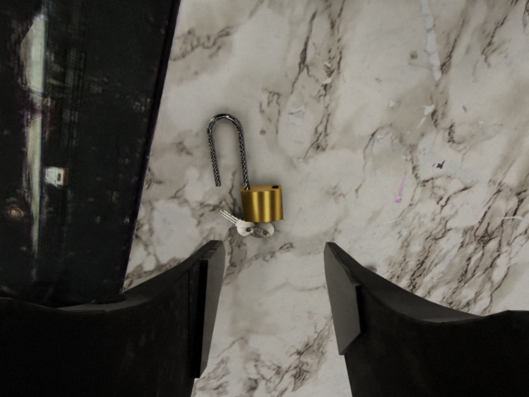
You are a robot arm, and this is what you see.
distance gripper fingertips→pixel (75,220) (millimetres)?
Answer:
160
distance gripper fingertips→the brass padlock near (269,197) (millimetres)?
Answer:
54
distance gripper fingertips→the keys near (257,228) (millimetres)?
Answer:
64
